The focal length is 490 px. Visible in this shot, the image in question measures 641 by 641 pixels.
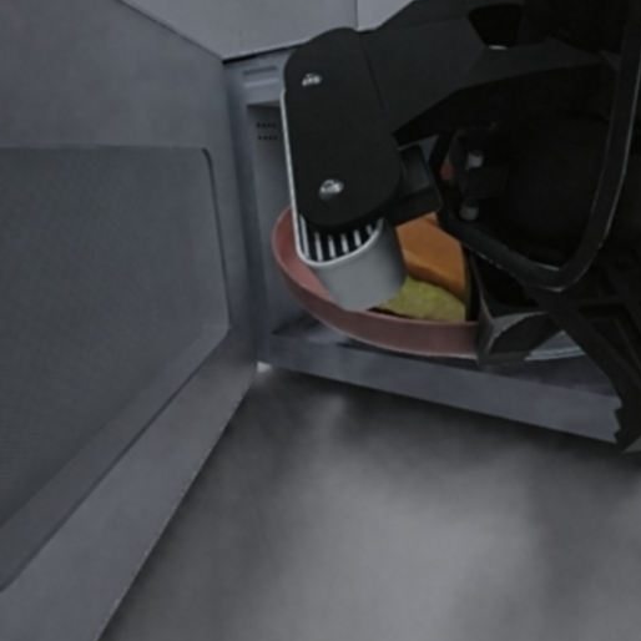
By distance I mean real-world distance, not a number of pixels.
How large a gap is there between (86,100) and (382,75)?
0.13m

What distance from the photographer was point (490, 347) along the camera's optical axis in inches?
8.27

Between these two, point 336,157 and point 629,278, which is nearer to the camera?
point 336,157

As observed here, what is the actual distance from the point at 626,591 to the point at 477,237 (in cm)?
18.6

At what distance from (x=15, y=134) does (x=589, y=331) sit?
7.03 inches

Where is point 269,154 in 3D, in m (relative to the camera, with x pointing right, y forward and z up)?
(-0.039, 0.386, 0.130)

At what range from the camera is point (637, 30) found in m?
0.06

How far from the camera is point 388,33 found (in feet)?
0.44

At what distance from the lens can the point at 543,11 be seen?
0.11 meters

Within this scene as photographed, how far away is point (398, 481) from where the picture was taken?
0.29 m

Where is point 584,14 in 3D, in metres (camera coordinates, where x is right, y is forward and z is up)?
(0.056, 0.101, 0.065)

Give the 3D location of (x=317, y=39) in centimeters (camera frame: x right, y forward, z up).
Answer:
(-0.1, 14.5, 8.3)

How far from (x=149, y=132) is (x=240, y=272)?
0.15m

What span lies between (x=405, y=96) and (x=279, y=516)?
0.23 m

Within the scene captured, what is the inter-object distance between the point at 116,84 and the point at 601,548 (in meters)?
0.30

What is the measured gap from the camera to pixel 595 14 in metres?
0.10

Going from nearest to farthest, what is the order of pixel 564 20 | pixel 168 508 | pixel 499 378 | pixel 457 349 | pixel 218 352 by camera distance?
pixel 564 20 < pixel 457 349 < pixel 168 508 < pixel 499 378 < pixel 218 352

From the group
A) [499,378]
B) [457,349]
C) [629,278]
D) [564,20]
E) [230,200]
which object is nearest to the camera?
[564,20]

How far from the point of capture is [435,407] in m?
0.37

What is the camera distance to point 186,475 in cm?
27.5

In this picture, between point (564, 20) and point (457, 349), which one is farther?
point (457, 349)

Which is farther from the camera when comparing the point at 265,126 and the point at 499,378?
the point at 265,126

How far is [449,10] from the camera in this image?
0.12 metres
